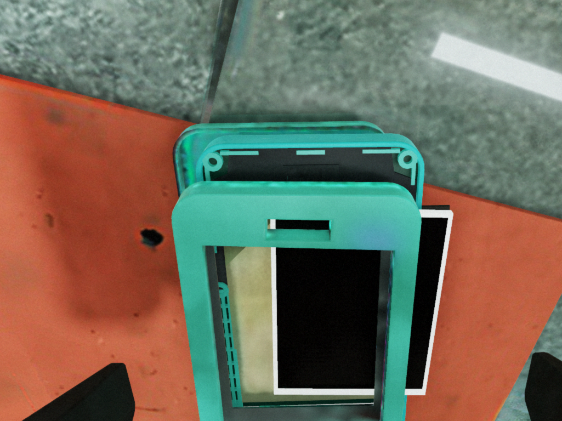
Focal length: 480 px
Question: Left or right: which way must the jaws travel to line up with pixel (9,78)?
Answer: To center on pixel (9,78), the arm must translate left.

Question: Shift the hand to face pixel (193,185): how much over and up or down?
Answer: The planar move that aligns the end effector with pixel (193,185) is 1.1 inches to the left and 1.7 inches up.

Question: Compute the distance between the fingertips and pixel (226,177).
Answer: Distance from the fingertips to pixel (226,177): 2.0 inches.

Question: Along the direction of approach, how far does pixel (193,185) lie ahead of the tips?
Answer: Pixel (193,185) lies ahead of the gripper tips, along the gripper axis, by 0.4 inches.

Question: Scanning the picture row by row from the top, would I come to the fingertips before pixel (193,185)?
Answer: No.

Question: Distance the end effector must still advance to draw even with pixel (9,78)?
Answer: For the fingertips to be even with pixel (9,78), the arm must advance 1.2 inches.

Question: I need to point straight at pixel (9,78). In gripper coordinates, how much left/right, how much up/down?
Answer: Aligning the claw with pixel (9,78) in the gripper frame takes 2.9 inches to the left and 2.4 inches up.

